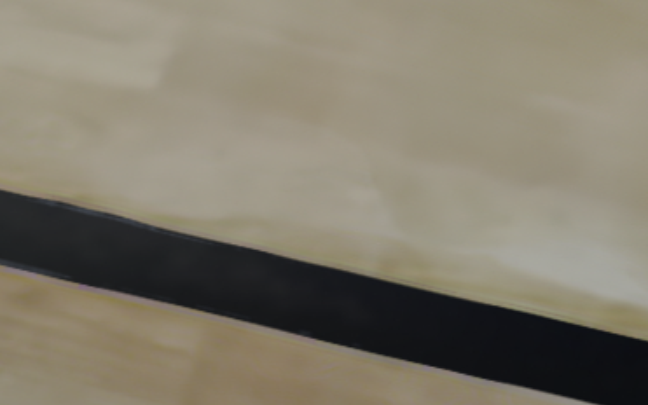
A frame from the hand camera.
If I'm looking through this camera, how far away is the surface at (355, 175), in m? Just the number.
0.556
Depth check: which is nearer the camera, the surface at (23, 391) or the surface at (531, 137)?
surface at (23, 391)
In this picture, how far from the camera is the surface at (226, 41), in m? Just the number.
0.605
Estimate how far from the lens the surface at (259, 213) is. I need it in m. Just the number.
0.537
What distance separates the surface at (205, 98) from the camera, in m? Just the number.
0.579
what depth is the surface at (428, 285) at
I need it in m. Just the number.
0.520
